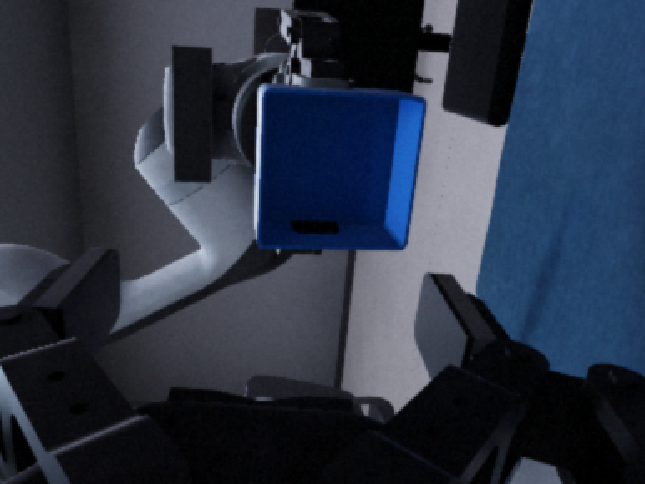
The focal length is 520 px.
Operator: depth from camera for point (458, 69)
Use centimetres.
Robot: 163.6 cm.
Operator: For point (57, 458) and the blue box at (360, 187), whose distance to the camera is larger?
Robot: The blue box at (360, 187).
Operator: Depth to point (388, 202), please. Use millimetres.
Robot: 250 mm.
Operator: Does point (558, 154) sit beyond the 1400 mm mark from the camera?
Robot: Nope.
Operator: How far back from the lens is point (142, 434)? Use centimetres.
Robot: 6.4 cm.
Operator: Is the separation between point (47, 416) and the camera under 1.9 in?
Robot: Nope.
